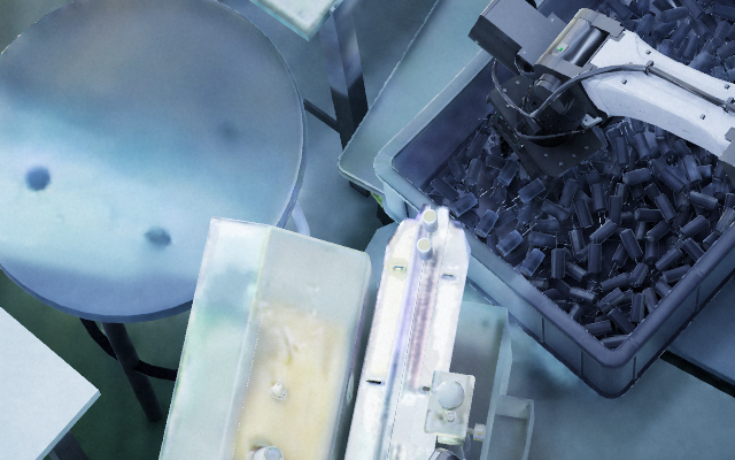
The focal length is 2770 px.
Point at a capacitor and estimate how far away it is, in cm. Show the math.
Location: (675, 182)
Opposite edges: (660, 171), (683, 190)
Size in the image = sqrt((683 - 660)^2 + (190 - 171)^2) = 30 px
Physical size: about 2.9 cm
Distance from the camera = focal length * physical size / size in the image = 2770 * 2.9 / 30 = 267.8 cm
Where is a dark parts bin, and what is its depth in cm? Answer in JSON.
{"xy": [695, 296], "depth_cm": 260.0}
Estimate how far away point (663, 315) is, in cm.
253.7
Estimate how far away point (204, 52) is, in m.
2.713
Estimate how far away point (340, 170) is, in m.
2.759
